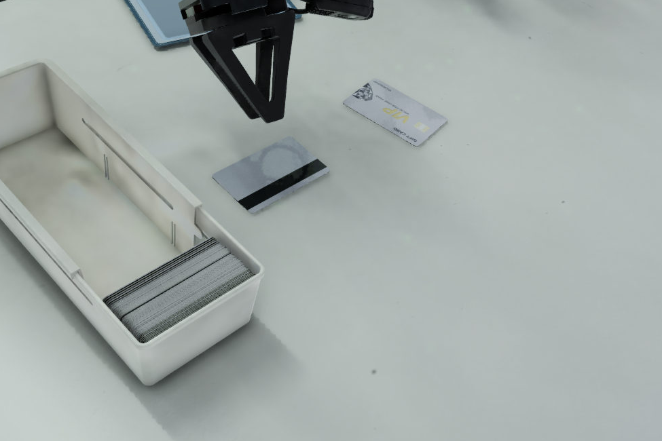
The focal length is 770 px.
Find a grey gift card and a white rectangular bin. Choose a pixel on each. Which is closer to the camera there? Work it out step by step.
Grey gift card: at (401, 110), depth ≈ 71.4 cm
White rectangular bin: at (53, 196), depth ≈ 59.0 cm
Depths: 59.0 < 71.4
Answer: white rectangular bin
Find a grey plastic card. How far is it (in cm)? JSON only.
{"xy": [285, 169], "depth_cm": 64.5}
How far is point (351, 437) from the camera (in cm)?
49.8
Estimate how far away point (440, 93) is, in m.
0.741
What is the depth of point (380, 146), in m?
0.681
